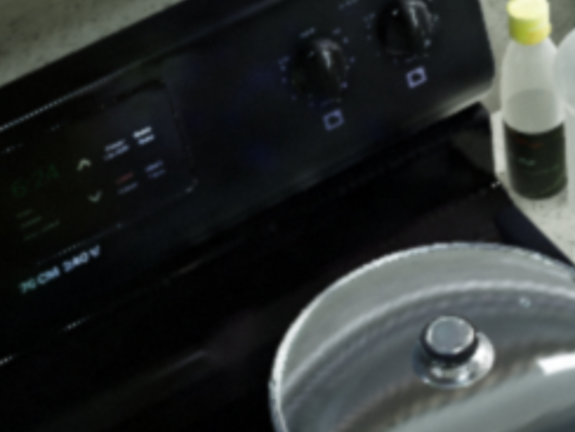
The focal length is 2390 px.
From where the picture was taken, the glass lid at x=394, y=376 is about 171 cm away.
Along the camera's viewing axis, pixel x=253, y=421 is 183 cm out.
Between pixel x=533, y=161 and the glass lid at x=394, y=376, the distance is 34 cm.
The actual distance between pixel x=102, y=138 and pixel x=34, y=324 is close to 15 cm.
Pixel x=533, y=161 has a depth from the camera of 198 cm.
Pixel x=258, y=185 is at a depth of 179 cm.
From where the picture was taken, pixel x=135, y=199 is about 174 cm away.
